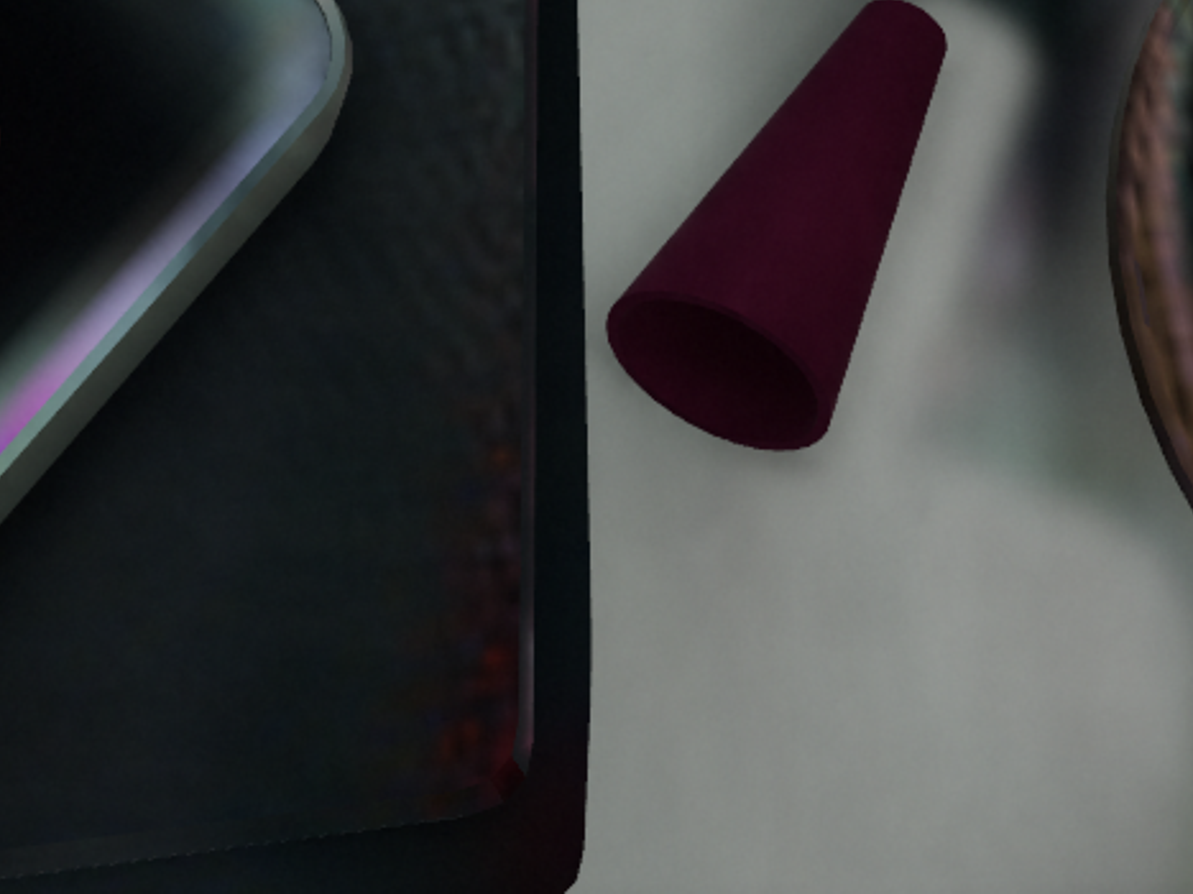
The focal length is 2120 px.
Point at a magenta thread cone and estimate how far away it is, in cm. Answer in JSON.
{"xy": [780, 320], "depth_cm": 40.9}
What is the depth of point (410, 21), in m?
0.193
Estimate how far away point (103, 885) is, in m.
0.166
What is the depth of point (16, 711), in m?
0.165
